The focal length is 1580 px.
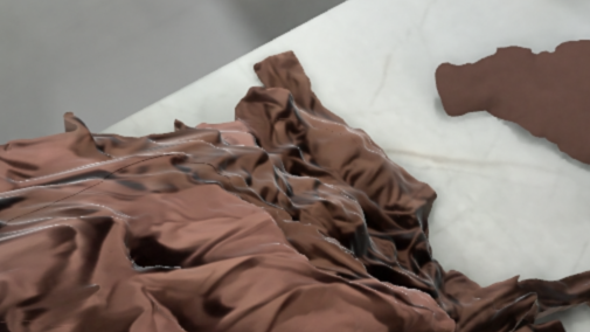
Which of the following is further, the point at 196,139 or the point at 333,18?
the point at 333,18

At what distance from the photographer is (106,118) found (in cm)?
272.1

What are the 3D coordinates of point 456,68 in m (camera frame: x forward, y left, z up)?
(1.659, -0.169, 0.102)

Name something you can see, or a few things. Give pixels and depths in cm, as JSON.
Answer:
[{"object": "brown cloth", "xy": [550, 89], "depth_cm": 164.7}, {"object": "heaped brown garment", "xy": [116, 219], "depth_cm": 133.0}]

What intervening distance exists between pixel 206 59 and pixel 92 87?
20.9cm

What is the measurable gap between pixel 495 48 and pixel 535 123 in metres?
0.114

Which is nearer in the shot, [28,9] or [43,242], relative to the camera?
[43,242]

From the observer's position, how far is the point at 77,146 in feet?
5.018

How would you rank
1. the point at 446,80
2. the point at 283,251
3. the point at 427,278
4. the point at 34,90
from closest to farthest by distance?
the point at 283,251
the point at 427,278
the point at 446,80
the point at 34,90

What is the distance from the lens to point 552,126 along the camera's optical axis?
163.3cm

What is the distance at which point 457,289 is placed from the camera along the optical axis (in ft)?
4.994

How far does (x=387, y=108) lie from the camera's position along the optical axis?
1.651 metres

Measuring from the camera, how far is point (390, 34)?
1707 mm

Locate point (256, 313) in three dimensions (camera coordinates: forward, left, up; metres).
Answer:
(1.288, 0.031, -0.121)

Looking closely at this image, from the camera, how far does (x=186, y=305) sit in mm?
1302

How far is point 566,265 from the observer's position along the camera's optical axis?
1.559 meters

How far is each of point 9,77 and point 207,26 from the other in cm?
36.7

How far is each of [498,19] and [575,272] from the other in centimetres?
32.3
